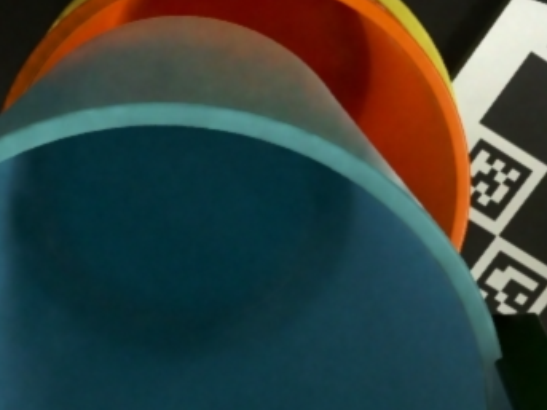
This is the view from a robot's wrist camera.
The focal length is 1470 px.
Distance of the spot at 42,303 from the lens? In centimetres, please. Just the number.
23.6
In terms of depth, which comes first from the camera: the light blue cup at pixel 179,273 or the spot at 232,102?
spot at 232,102
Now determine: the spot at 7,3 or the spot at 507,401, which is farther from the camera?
spot at 7,3
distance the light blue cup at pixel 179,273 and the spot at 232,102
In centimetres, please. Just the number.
9.1
